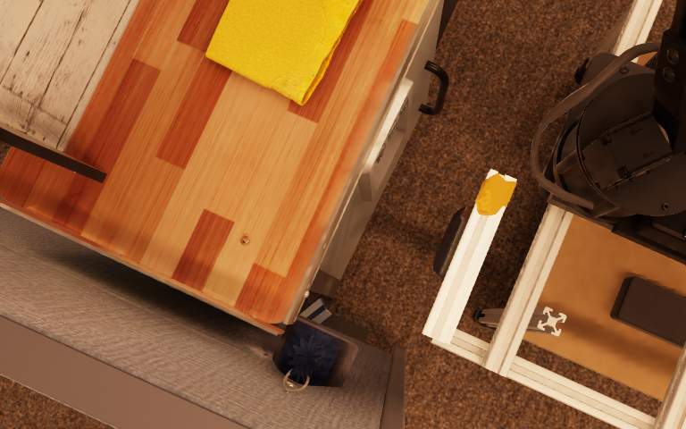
Depth-wise, which is further back, pixel (52, 194) or pixel (385, 223)? Reply in plain English.
Answer: Out of pixel (52, 194) and pixel (385, 223), the one further from the camera is pixel (385, 223).
Depth-wise, which is further back, pixel (486, 34) or pixel (336, 100)? Reply in plain English.
Answer: Out of pixel (486, 34) and pixel (336, 100), the one further from the camera is pixel (486, 34).
Depth-wise, which is further back, pixel (457, 405) or pixel (21, 372)? Reply in plain English.
Answer: Out of pixel (457, 405) and pixel (21, 372), the one further from the camera is pixel (457, 405).
Quick one: depth of pixel (387, 331)? I need it in millimeters. Reply in plain English.
Answer: Pixel (387, 331) appears at a camera distance of 1088 mm.
In the actual world, pixel (387, 331) is how far from pixel (385, 223)? I need it in millimeters. Reply in plain English.
Answer: The Euclidean distance from pixel (387, 331) to pixel (385, 223) measures 171 mm.
